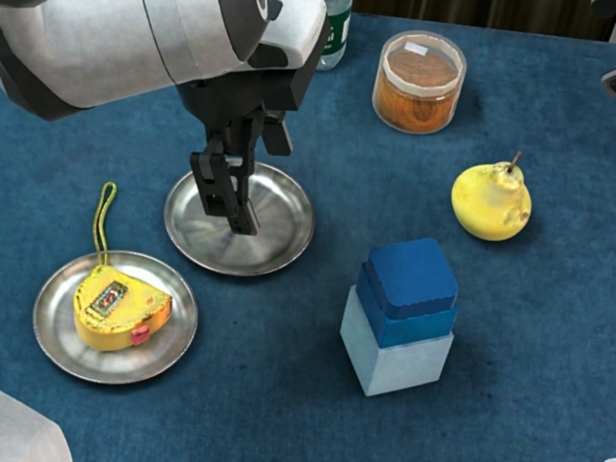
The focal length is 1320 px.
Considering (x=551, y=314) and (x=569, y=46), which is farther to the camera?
(x=569, y=46)

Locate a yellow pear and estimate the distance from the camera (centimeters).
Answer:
[502,190], 118.8 centimeters

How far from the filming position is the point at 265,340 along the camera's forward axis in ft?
3.754

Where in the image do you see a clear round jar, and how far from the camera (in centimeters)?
(389,103), 130.3 centimeters

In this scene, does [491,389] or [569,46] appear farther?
[569,46]

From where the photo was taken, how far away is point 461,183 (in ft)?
4.016

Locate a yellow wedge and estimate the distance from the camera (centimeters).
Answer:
[113, 315], 110.0 centimeters

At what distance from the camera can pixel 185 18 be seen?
815 mm

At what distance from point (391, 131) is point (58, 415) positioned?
17.84 inches

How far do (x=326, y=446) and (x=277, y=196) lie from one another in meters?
0.269

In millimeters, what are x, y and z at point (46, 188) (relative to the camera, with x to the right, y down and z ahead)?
(-242, -40, 1225)

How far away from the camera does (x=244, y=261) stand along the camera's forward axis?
1.194 metres

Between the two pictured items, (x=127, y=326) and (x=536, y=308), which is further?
(x=536, y=308)

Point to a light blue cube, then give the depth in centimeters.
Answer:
[405,369], 110.3 centimeters

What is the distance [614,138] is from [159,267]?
49.8 centimetres

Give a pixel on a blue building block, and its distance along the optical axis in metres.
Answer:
(406,278), 1.046 metres

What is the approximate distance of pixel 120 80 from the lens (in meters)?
0.838

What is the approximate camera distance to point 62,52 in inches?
32.19

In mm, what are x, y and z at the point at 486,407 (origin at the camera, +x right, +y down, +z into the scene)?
(152, 150, 1126)

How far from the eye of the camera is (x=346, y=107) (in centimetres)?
133.6

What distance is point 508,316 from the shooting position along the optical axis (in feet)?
3.905

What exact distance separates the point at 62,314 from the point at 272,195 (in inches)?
9.26
